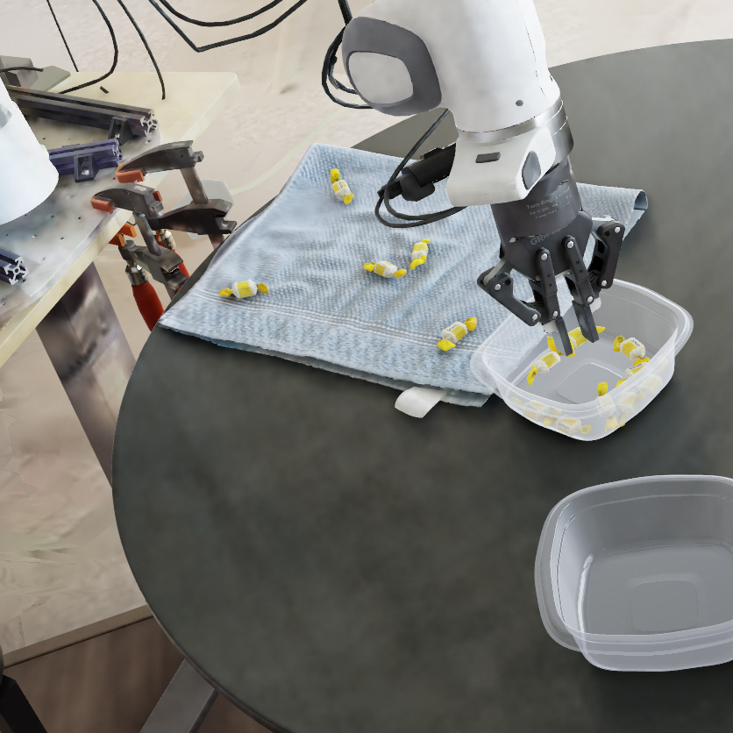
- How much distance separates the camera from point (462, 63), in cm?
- 122 cm.
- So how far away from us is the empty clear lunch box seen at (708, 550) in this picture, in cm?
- 125 cm.
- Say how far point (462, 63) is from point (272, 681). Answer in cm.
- 51 cm.
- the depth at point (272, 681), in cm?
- 127 cm.
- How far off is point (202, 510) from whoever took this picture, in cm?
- 145 cm.
